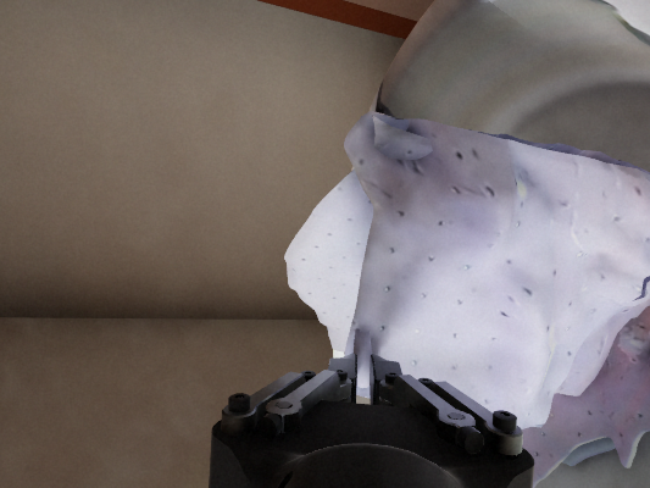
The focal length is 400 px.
The camera's distance to the spot at pixel (582, 56) comes out to 32.6 centimetres.
From where the picture was taken, the spot at pixel (471, 244) is about 20.9 centimetres away.
The distance from the camera to the spot at pixel (607, 448) is 32.0 centimetres.
A straight line from the spot at pixel (582, 56) to the spot at pixel (640, 118) would be 7.1 centimetres long.
The Euclidean distance from the spot at pixel (534, 292) to the spot at pixel (462, 380) measures 6.9 centimetres.
The actual distance between the spot at pixel (607, 448) and the spot at pixel (471, 244) is close to 25.0 centimetres.
The distance from the camera to the spot at pixel (640, 118) is 32.7 centimetres.
The camera depth at the spot at pixel (462, 380) is 23.3 centimetres.
